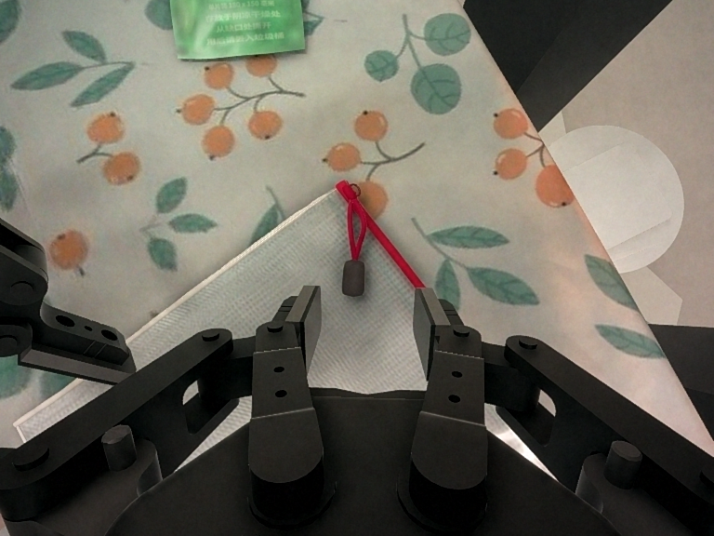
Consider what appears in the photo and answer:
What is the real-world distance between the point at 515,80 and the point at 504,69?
24 millimetres

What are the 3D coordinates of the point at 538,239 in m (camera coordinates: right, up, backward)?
(0.111, 0.017, -0.221)

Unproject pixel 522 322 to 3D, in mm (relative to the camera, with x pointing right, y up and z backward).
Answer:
(98, -32, -216)

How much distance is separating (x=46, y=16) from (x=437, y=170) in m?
0.281

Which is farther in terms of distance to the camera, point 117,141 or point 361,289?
point 117,141

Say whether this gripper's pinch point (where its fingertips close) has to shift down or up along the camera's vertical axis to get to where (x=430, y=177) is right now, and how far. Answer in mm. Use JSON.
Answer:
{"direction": "up", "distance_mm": 75}

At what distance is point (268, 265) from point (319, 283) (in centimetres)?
3.2

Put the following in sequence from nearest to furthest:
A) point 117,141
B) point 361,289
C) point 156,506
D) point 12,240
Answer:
point 156,506, point 12,240, point 361,289, point 117,141

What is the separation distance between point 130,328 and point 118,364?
87 millimetres

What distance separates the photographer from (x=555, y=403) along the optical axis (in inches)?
3.51

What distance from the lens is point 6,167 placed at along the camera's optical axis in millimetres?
230

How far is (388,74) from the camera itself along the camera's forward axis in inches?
9.20

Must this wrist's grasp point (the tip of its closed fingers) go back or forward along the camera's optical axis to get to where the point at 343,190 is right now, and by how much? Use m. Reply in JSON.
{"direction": "forward", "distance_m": 0.060}

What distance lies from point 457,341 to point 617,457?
0.149 ft

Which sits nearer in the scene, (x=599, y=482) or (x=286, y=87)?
(x=599, y=482)

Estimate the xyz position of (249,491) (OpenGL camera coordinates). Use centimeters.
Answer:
(-1.8, -3.7, -6.0)

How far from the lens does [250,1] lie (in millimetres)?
231

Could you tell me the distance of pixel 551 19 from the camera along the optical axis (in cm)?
33.7

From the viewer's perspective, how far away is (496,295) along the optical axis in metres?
0.218

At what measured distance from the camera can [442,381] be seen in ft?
0.267

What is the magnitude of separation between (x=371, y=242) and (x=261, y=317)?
79mm

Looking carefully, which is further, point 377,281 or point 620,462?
point 377,281

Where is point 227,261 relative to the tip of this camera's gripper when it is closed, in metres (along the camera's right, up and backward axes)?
(-0.084, 0.022, -0.068)

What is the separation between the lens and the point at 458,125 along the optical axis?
0.752ft

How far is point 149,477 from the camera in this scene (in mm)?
74

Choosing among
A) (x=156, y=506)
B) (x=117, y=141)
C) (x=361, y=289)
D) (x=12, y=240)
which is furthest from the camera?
(x=117, y=141)

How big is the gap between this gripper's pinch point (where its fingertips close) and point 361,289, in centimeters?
5.4
